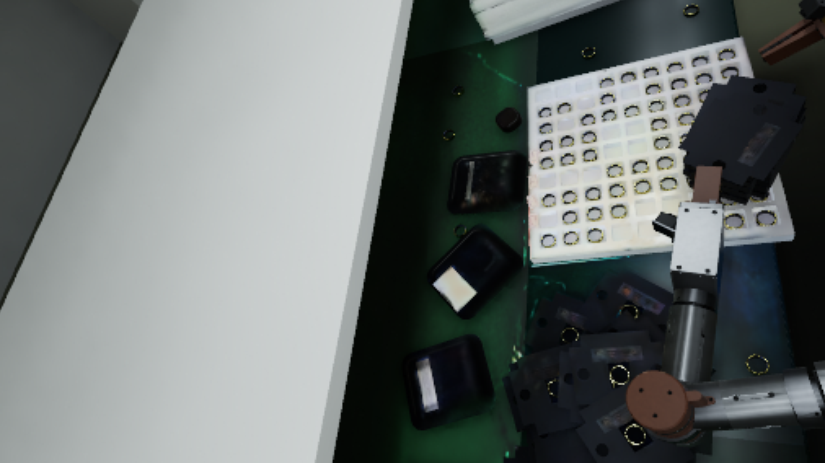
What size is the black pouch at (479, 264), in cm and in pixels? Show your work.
Actual size ≈ 13.9 cm
Edges: (443, 301), (503, 241)
Size in pixels = √((503 − 443)² + (301 − 241)²) = 85 px
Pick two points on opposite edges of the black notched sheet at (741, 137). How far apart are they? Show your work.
Actual size ≈ 11.0 cm
Edges: (704, 110), (775, 162)
Size in pixels = √((775 − 704)² + (162 − 110)²) = 88 px
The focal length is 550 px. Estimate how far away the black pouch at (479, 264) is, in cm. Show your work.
Depth = focal length × actual size ÷ size in pixels = 550 × 13.9 ÷ 85 = 89.9 cm
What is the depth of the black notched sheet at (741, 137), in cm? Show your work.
Depth = focal length × actual size ÷ size in pixels = 550 × 11.0 ÷ 88 = 68.8 cm
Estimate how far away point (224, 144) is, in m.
0.560
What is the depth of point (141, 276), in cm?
52.7
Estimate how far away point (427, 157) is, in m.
1.072
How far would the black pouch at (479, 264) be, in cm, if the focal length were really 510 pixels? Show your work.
Depth = focal length × actual size ÷ size in pixels = 510 × 13.9 ÷ 85 = 83.4 cm
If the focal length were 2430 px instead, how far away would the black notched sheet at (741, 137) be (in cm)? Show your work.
Depth = focal length × actual size ÷ size in pixels = 2430 × 11.0 ÷ 88 = 303.8 cm
